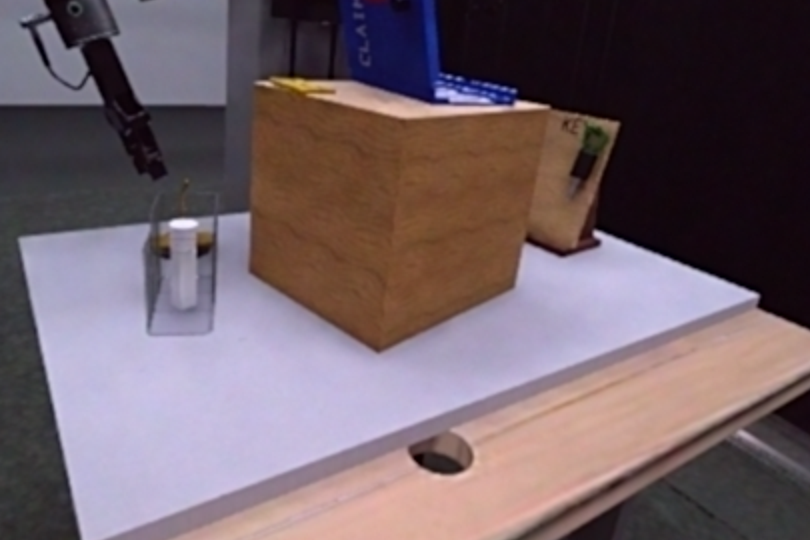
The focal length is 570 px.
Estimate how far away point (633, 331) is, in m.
0.617
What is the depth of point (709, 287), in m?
0.752
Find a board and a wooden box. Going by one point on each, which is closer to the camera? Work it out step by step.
Board: pixel (549, 219), depth ≈ 83.8 cm
Wooden box: pixel (355, 167), depth ≈ 50.8 cm
Comparison: 50.8 < 83.8
Closer: wooden box
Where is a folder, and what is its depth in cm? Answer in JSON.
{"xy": [405, 9], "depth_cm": 52.6}
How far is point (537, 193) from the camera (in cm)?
85.7
